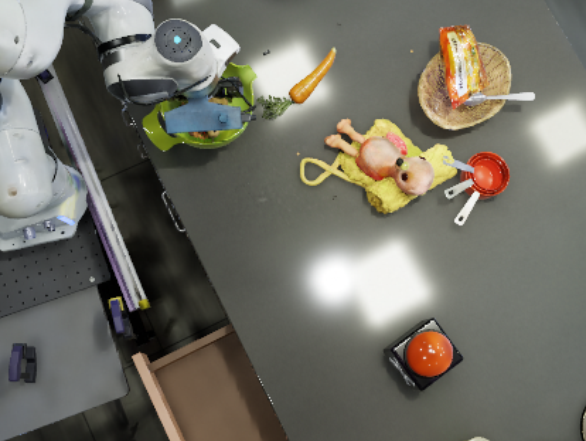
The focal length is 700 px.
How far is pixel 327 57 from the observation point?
1.47m

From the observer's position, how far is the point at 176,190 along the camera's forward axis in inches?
56.43

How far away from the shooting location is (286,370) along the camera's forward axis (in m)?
1.37

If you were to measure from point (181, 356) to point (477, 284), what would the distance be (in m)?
0.63

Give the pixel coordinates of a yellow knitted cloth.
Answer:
[391,194]

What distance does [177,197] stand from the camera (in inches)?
56.31

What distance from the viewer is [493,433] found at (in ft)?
4.53

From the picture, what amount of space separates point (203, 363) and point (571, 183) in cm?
88.0

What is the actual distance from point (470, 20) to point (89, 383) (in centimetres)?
115.6

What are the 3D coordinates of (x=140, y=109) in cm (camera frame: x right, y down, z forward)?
(-31.8, -23.1, 146.5)

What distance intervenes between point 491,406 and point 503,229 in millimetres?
365

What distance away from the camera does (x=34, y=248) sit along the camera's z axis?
1.53m

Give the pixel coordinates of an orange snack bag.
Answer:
[460,88]

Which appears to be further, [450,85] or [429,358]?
[450,85]

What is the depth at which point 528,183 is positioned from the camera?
150.7cm

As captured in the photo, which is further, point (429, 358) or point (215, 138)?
point (215, 138)

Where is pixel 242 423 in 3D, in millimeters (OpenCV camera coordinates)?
(-106, 427, 1466)

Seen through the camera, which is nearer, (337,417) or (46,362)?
(337,417)

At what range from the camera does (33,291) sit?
1505 mm
